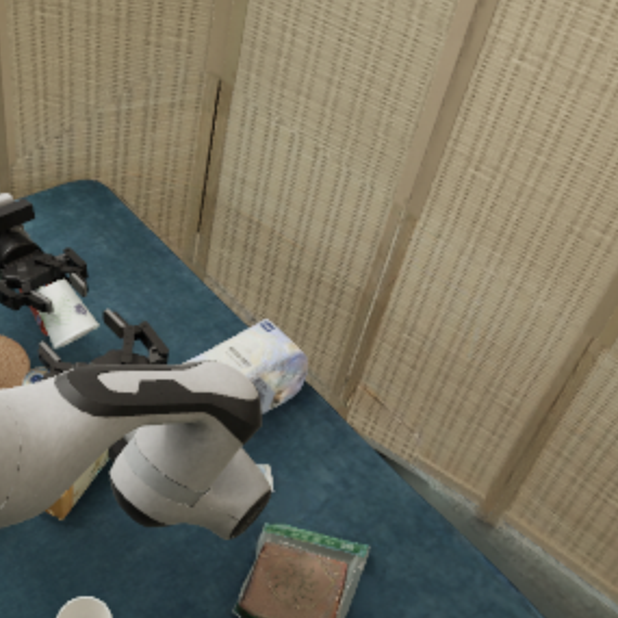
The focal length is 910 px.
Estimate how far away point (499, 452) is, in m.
2.277
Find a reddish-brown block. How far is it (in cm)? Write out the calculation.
Location: (293, 573)
Endpoints: (252, 570), (348, 605)
Size in pixels = √((348 − 252)² + (605 − 570)²) = 102 px
Real size ≈ 15.6 cm
Distance = focal length × real size ÷ size in pixels = 910 × 15.6 ÷ 102 = 139.2 cm
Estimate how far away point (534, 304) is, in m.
1.969
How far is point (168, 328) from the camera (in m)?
1.712
